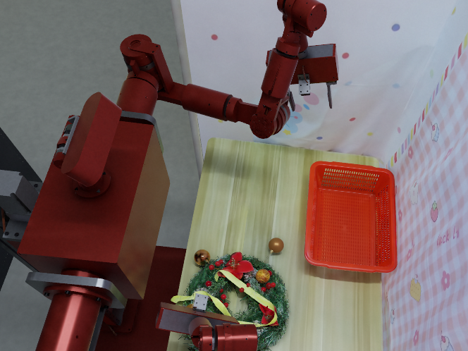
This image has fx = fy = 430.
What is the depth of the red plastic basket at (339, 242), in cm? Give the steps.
True size ≈ 27.2 cm
Edge pixels: (306, 214), (396, 219)
Size in pixels = sqrt((396 - 306)^2 + (219 - 214)^2) = 90 px
Depth = focal length * true size / size in pixels = 430 * 27.2 / 90 = 130.0 cm
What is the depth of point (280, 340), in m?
1.216
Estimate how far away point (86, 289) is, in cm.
75.9
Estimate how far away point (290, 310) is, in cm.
125.7
